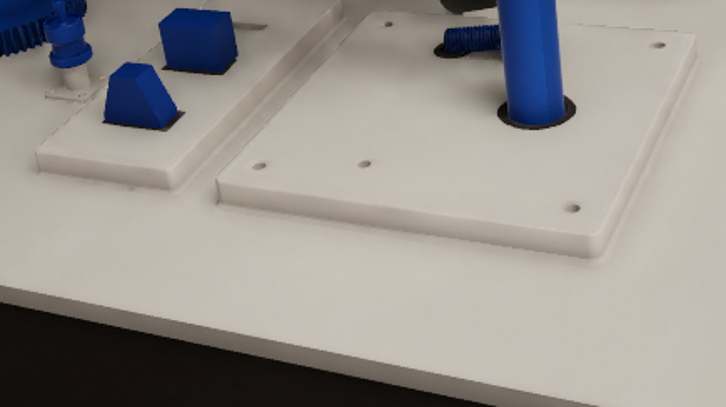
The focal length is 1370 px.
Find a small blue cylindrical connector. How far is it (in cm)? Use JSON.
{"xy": [60, 37], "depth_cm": 45.2}
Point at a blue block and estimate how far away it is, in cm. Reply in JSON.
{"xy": [202, 39], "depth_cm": 44.0}
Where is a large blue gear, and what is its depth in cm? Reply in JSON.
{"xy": [2, 29], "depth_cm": 50.0}
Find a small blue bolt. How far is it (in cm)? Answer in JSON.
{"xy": [478, 35], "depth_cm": 42.1}
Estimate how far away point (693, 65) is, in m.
0.41
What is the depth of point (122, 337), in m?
0.35
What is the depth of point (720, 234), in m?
0.34
